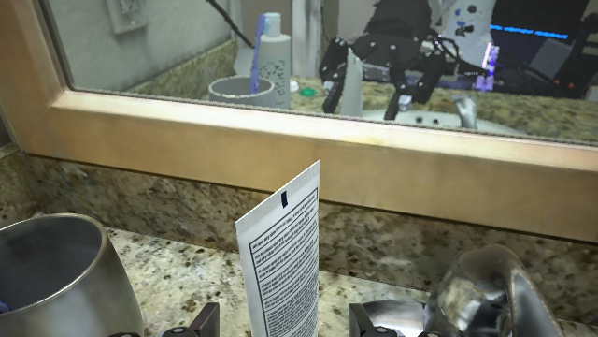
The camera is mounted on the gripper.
Query: How do the white tube at x=281, y=241 and the chrome faucet at x=485, y=286 compare, which is closer to the camera?
Result: white tube
Query: How far is pixel x=434, y=145 from where the picture was taken in inches? Digits only.
Result: 9.8
Query: Estimate depth: pixel x=574, y=273. [inches] Digits only.
Result: 10.6
Query: Depth comparison between pixel x=12, y=140 and pixel x=349, y=153: which is farther?
Result: pixel x=12, y=140
Query: How far does the camera sit from pixel x=519, y=224 in inches? Digits only.
Result: 10.2
Query: What's the depth of pixel x=427, y=219 in this frame in inches? Digits only.
Result: 11.0
Query: Could you work out the distance between the chrome faucet at x=485, y=286 and pixel x=12, y=140 in inches? Digits only.
Result: 18.0
Query: Along the viewing direction, how far away is pixel x=306, y=116 in inches? Digits only.
Result: 10.8
